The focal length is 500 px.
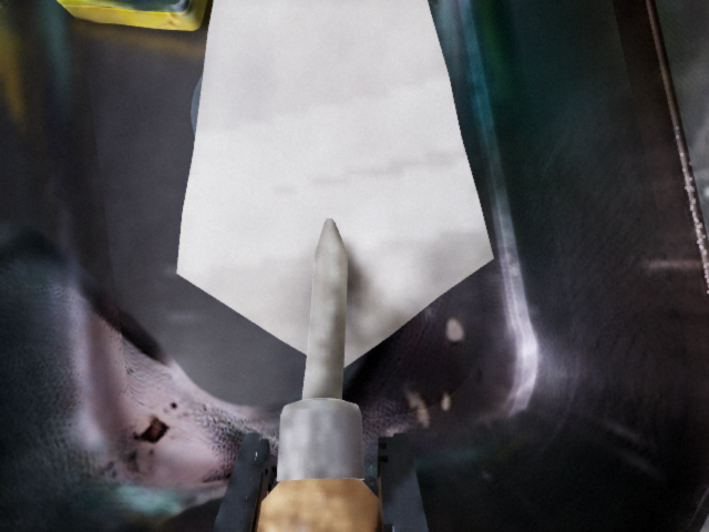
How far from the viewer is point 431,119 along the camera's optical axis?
0.160 m

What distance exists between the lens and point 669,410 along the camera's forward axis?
0.180 meters

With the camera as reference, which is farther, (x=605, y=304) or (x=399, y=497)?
(x=605, y=304)

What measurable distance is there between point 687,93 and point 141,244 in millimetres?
259

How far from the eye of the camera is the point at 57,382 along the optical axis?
26.0 cm

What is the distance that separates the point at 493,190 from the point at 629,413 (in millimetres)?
133

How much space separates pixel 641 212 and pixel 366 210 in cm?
10.4

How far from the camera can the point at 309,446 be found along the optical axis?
10.7 centimetres

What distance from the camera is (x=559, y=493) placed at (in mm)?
208

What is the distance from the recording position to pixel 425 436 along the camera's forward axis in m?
0.271

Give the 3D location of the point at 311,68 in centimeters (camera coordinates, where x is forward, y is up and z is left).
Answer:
(16.1, 6.3, 1.4)

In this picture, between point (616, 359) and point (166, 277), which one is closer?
point (616, 359)

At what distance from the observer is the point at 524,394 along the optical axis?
0.875ft

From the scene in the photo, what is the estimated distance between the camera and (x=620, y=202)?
196mm

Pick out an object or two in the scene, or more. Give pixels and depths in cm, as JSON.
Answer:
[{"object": "trowel", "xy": [324, 146], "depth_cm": 16.2}]

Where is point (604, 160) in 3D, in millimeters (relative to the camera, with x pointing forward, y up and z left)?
(202, 42, -100)

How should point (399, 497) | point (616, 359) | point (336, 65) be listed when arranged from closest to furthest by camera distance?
1. point (399, 497)
2. point (336, 65)
3. point (616, 359)

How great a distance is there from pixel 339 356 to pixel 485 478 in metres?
0.159
